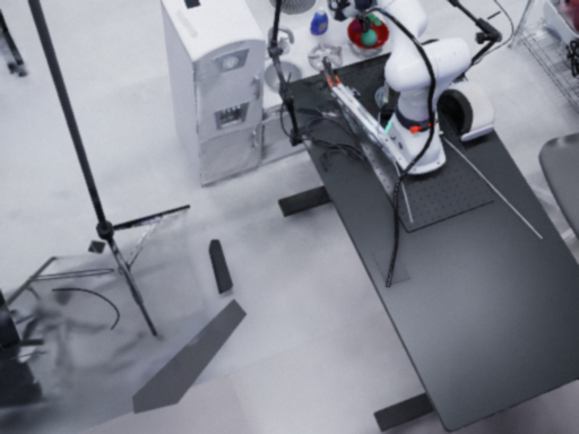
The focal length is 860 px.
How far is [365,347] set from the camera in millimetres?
3189

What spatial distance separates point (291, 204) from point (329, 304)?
1.389 ft

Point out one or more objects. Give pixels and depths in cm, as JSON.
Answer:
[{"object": "white rounded arch", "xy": [477, 113], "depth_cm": 268.4}, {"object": "toy fridge door", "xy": [216, 68], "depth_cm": 282.1}, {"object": "toy freezer door", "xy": [231, 146], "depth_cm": 327.7}]

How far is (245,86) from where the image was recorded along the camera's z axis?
2981mm

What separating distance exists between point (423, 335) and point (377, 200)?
0.447 m

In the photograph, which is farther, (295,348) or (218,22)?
(295,348)

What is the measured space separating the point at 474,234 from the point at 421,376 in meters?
0.485

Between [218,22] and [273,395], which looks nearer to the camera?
[218,22]

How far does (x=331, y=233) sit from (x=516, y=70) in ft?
3.915

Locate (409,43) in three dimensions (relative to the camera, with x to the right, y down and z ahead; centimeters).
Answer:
(33.0, -47.5, 236.0)

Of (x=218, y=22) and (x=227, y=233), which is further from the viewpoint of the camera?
(x=227, y=233)

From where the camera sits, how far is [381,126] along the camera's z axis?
9.030ft

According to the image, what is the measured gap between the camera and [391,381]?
10.275 ft

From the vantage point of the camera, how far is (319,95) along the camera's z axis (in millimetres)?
2811

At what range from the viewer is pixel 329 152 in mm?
2696

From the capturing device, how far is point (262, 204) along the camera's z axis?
3455 millimetres

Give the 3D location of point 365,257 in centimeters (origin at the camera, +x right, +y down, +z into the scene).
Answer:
(22.5, 11.8, 254.2)

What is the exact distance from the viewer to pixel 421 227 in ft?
8.491
